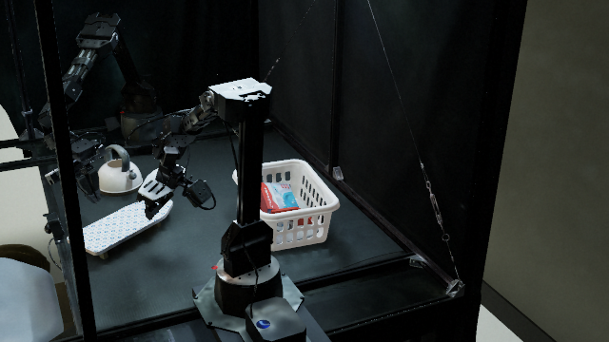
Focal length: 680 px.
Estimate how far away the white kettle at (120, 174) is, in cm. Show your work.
True size ≈ 13.4 cm
Edge pixels: (120, 146), (120, 196)
Size in pixels = 196 − 146 = 50 px
Distance = focal length × true size ÷ size in pixels = 680 × 13.4 ÷ 50 = 182.2 cm
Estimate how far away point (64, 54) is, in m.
2.061
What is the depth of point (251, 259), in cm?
124.6
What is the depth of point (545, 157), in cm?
222.0
